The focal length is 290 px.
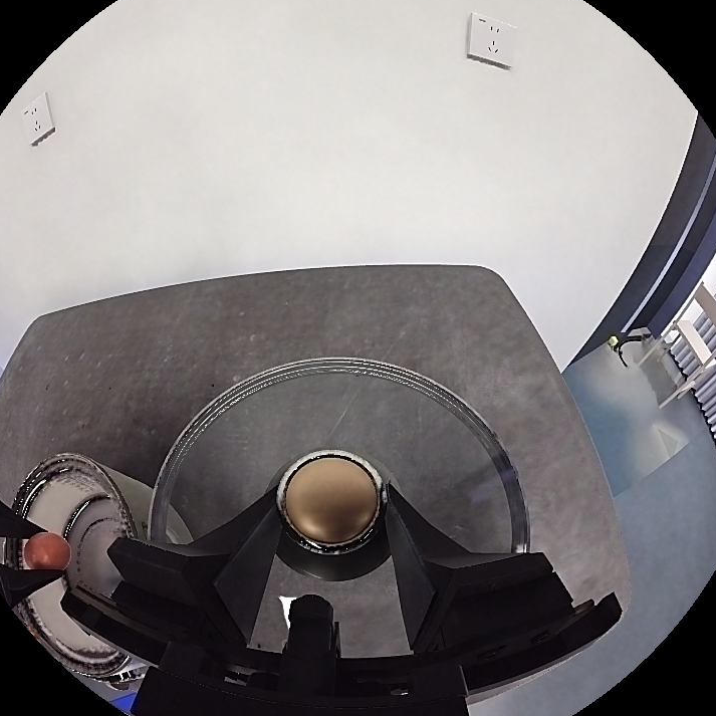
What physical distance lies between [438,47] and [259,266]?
554mm

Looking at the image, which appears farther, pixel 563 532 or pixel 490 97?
pixel 490 97

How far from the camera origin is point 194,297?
0.536 metres

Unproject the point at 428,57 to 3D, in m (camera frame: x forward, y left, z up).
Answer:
(0.279, -0.117, 0.477)

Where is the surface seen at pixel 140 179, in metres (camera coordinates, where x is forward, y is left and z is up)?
(0.365, 0.406, 0.335)

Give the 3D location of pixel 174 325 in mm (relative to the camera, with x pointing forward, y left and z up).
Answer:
(485, 355, 61)

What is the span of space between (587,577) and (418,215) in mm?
682

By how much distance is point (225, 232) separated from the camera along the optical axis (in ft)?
1.645

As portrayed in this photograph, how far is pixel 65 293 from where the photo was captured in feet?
1.638

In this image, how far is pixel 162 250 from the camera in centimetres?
49.8

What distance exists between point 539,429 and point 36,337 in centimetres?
119.2

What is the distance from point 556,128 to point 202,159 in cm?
68.1

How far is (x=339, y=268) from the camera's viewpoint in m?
0.596

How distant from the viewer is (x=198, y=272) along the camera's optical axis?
562 mm

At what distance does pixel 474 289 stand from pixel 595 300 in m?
0.621

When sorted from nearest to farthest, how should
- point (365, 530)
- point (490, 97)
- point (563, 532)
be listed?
point (365, 530), point (563, 532), point (490, 97)

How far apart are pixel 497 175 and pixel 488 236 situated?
149 mm

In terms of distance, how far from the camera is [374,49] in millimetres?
268

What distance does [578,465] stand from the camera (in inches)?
13.14

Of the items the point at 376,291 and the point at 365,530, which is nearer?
the point at 365,530

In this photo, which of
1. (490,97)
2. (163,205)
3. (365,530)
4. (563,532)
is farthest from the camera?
(163,205)

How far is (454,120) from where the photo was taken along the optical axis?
0.371 metres
